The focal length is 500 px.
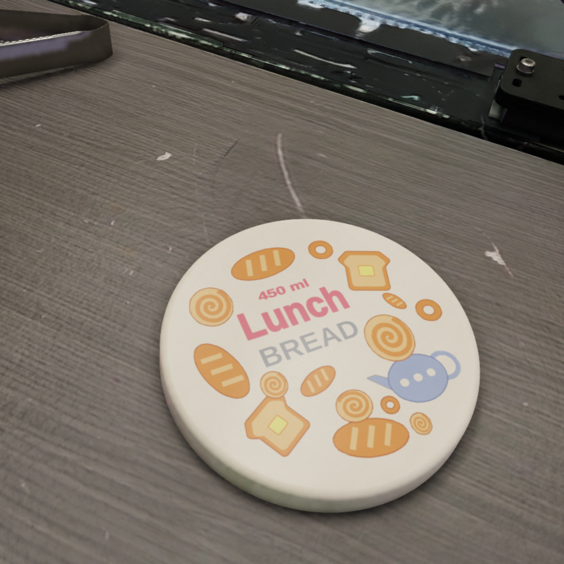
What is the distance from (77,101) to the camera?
0.319m

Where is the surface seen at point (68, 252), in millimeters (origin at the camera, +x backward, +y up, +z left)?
(-244, 14, 104)

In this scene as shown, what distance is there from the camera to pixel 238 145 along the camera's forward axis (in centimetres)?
30.5

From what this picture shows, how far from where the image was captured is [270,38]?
0.392 metres

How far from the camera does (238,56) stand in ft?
1.239

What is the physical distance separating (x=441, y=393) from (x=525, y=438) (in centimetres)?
4.1

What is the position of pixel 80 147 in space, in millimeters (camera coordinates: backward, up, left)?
(-291, 78, 117)

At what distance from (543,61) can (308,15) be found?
7.23 inches

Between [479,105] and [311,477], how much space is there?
29.5cm

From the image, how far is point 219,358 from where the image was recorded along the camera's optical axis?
0.656 ft

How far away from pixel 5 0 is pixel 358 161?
0.309 meters

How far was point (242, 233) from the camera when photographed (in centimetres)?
24.2

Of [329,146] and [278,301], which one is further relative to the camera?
[329,146]

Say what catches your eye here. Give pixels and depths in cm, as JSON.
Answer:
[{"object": "white patterned round lid", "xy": [300, 353], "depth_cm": 20.4}]

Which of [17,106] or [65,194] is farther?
[17,106]

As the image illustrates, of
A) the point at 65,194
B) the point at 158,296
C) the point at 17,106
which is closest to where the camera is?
the point at 158,296

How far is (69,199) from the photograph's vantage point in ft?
0.872

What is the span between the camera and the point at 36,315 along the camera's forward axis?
221mm
